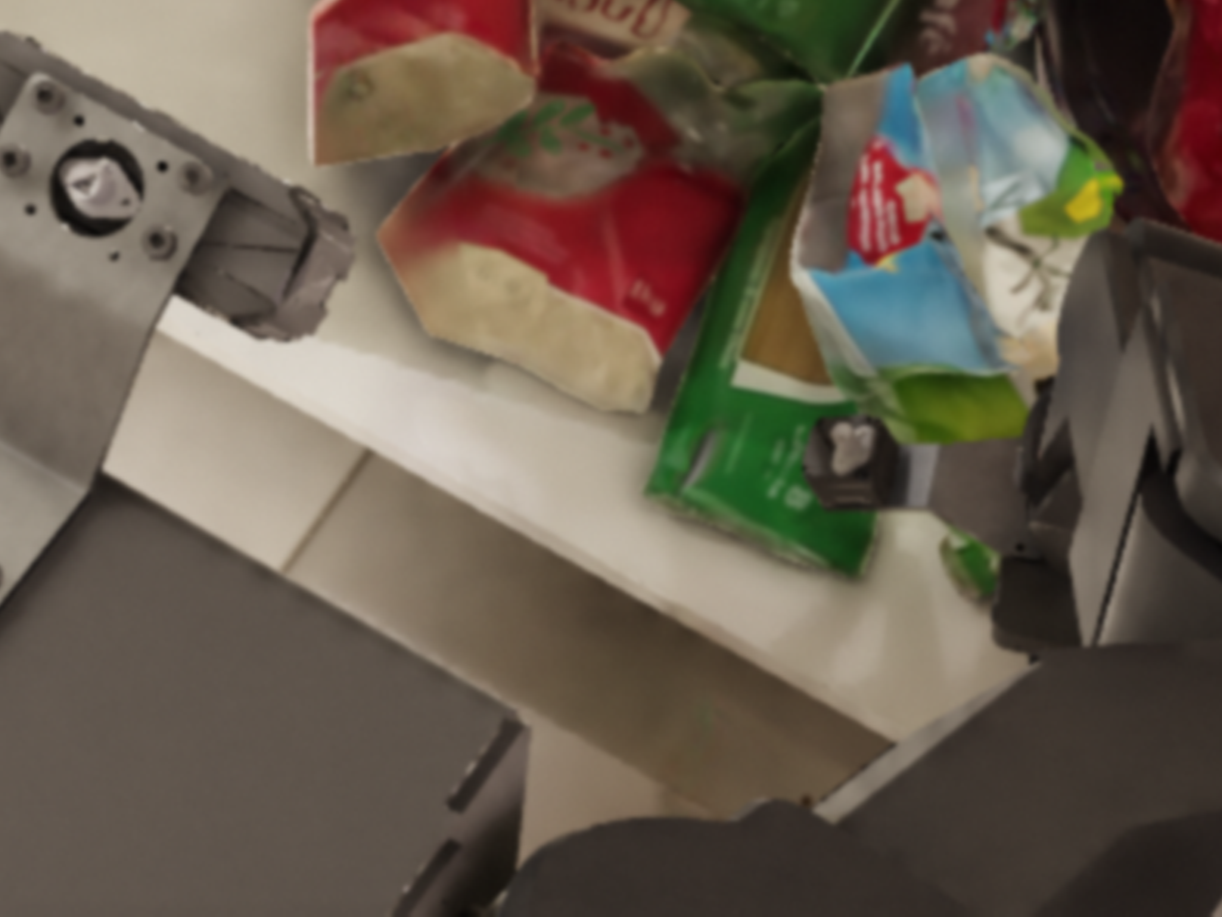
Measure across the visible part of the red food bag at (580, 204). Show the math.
Actual span ≈ 13.1 cm
Edge pixels: (491, 354), (673, 49)
Span in the image = √((673 - 491)² + (354 - 49)²) = 355 px
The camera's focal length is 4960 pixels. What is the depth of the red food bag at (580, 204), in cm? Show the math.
Depth = focal length × actual span / span in the image = 4960 × 13.1 / 355 = 183.0 cm
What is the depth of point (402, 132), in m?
1.82
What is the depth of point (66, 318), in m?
1.03
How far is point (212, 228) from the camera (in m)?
1.03
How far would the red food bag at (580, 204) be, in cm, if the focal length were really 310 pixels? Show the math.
Depth = focal length × actual span / span in the image = 310 × 13.1 / 355 = 11.4 cm
